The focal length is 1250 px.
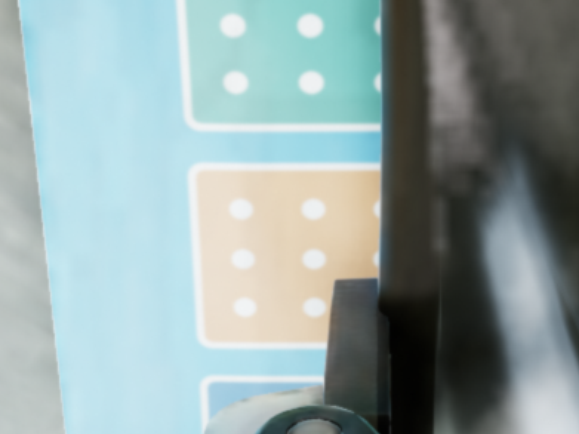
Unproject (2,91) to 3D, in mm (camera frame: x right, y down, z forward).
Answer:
(-48, -21, 212)

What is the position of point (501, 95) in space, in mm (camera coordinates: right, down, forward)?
(22, -12, 127)

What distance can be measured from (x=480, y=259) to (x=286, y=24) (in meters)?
0.045

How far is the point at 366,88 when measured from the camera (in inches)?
6.51

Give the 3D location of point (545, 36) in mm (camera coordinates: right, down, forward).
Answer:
(26, -18, 123)

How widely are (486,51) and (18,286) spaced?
12.3cm

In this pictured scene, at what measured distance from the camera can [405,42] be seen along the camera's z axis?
0.131m

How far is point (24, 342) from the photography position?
0.230 meters

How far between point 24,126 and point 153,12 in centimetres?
5.8

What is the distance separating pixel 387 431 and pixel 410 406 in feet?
0.078

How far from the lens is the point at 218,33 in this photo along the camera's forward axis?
163 mm

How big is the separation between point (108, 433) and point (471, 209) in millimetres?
85

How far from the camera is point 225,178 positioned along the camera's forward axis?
0.173m

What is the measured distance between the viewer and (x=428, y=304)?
0.141 meters

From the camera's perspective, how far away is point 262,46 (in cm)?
16.3

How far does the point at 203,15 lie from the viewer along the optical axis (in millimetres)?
162

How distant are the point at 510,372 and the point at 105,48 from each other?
0.068 m

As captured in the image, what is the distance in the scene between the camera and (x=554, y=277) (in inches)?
5.20
